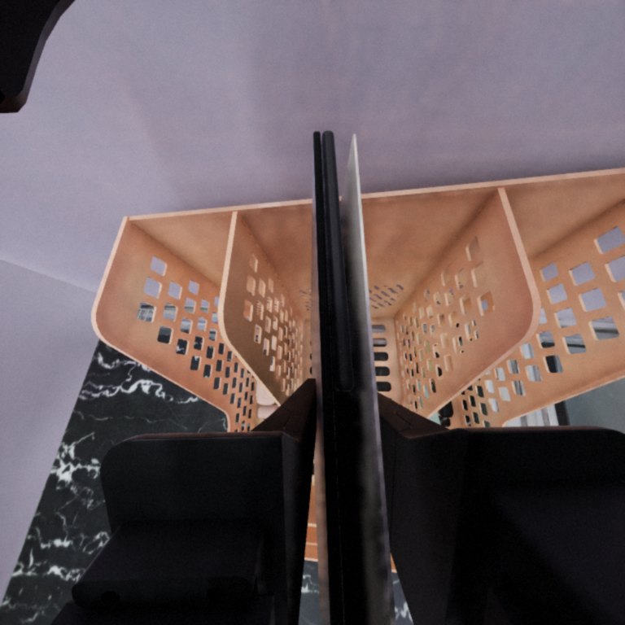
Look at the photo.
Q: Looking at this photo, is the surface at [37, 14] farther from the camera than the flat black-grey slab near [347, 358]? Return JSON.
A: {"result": false}
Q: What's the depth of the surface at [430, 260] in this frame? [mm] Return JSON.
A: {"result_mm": 197}
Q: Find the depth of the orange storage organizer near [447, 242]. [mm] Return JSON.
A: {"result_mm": 170}
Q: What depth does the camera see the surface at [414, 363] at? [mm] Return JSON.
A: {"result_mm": 275}
